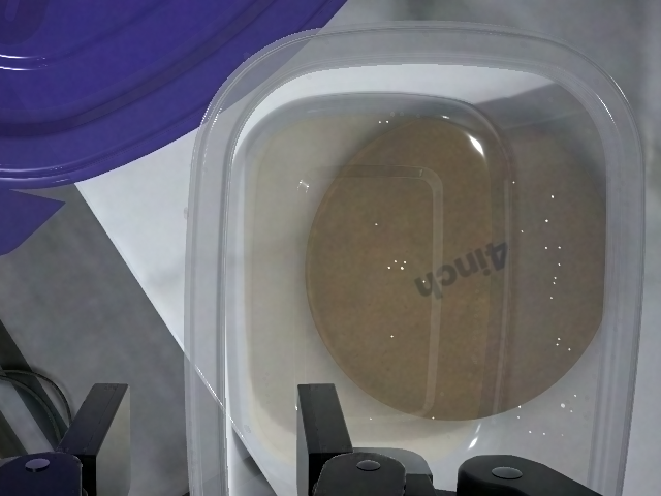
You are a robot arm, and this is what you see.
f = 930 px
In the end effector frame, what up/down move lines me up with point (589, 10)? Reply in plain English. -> The TCP, moving up or down in the tool frame to center on point (589, 10), needs to go 9 cm up.
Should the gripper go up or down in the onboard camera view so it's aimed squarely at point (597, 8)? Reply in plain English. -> In the camera picture, the vertical way to aim at point (597, 8) is up.
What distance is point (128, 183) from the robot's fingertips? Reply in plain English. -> The gap from the gripper tips to point (128, 183) is around 13 cm.
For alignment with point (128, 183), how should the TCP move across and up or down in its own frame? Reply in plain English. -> Aligning the claw with point (128, 183) in the tool frame takes 3 cm to the left and 4 cm up.
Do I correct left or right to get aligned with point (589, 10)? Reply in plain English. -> For alignment with point (589, 10), the direction of travel is right.
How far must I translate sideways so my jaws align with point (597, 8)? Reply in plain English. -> The lateral shift required before the jaws line up with point (597, 8) is 11 cm to the right.
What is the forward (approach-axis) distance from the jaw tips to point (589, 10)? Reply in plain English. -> Only counting the approach direction, point (589, 10) is forward of the fingertip plane by 13 cm.
